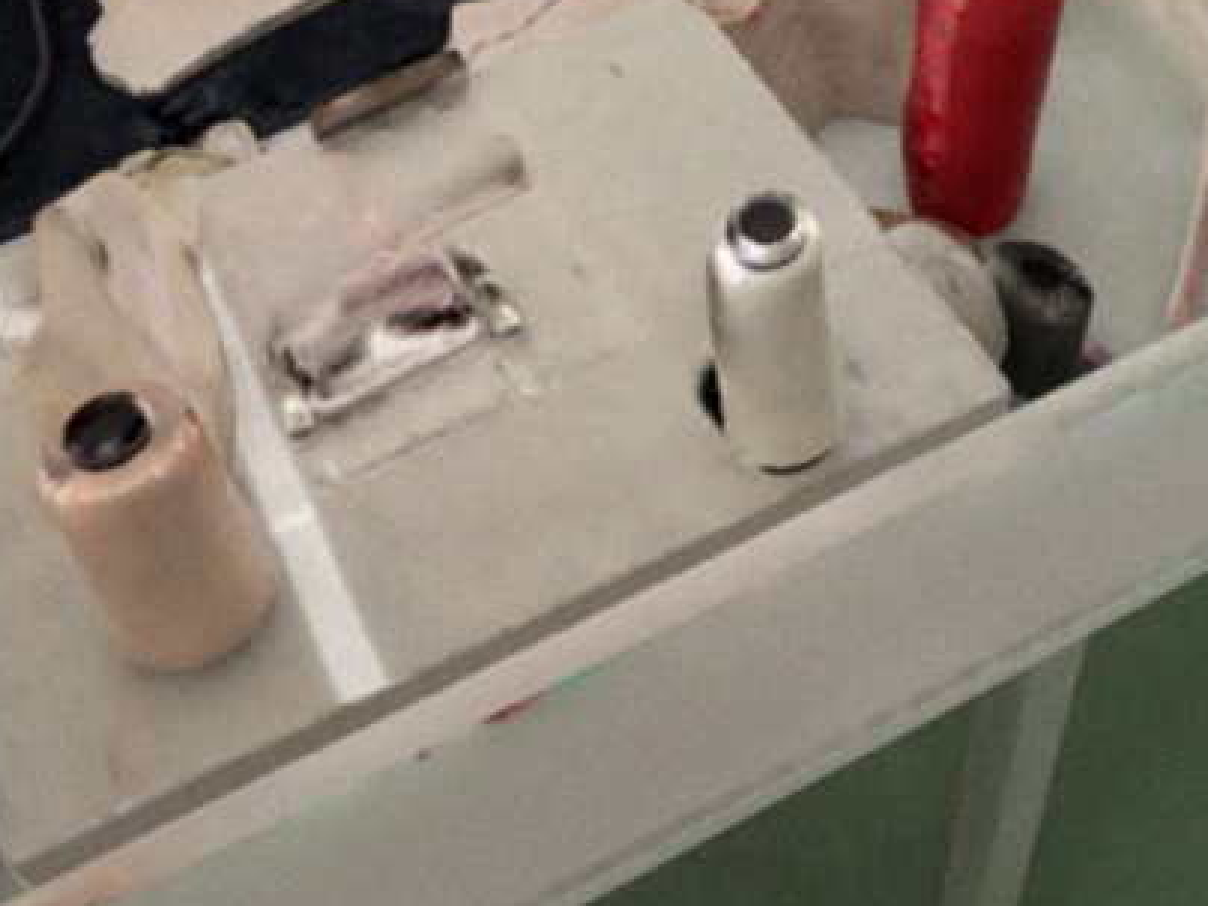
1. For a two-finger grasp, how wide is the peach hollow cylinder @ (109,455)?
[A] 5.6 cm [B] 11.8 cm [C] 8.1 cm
A
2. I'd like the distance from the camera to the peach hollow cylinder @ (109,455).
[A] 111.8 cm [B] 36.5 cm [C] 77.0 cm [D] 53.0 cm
D
